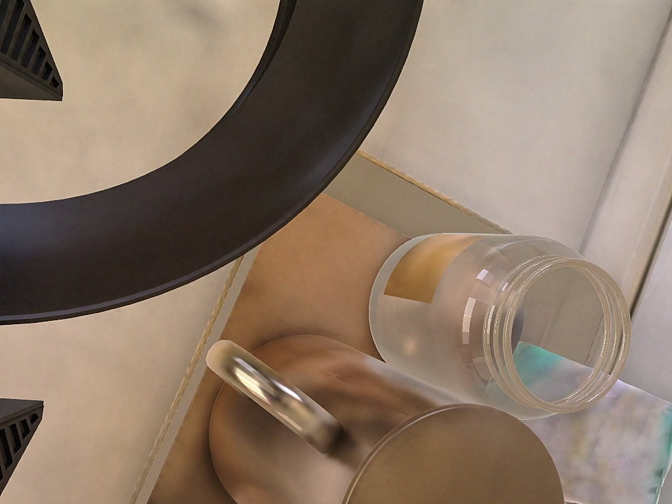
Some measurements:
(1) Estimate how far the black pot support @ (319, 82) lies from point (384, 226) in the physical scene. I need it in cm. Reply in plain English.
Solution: The distance is about 26.9cm.
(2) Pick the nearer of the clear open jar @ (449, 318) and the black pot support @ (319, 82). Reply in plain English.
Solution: I'd say the black pot support.
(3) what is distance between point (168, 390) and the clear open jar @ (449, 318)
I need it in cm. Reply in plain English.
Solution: Close to 16.8cm.
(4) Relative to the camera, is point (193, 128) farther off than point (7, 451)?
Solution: Yes
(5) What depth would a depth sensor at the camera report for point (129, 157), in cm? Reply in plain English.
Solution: That's 45.2cm.
